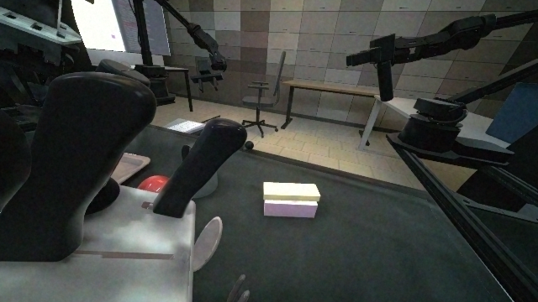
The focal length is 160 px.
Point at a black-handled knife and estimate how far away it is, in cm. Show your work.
Location: (203, 160)
Endpoints: (167, 216), (234, 120)
Span in the image = sqrt((234 - 167)**2 + (216 - 120)**2) = 117 px
Real span ~ 5.5 cm
Distance from the camera = focal length * real span / span in the image = 160 * 5.5 / 117 = 7.5 cm
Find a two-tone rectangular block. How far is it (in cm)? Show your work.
Location: (302, 195)
Endpoints: (263, 198), (319, 201)
Span in the image = sqrt((319 - 263)**2 + (201 - 198)**2) = 56 px
Real span ~ 7.4 cm
Distance from the camera = focal length * real span / span in the image = 160 * 7.4 / 56 = 21.1 cm
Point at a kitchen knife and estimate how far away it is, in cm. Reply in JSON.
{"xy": [74, 145], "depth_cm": 3.9}
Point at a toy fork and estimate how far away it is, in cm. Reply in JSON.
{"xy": [239, 283], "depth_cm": 6.7}
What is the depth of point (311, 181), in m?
0.295
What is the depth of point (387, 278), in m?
0.164
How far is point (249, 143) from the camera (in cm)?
37.0
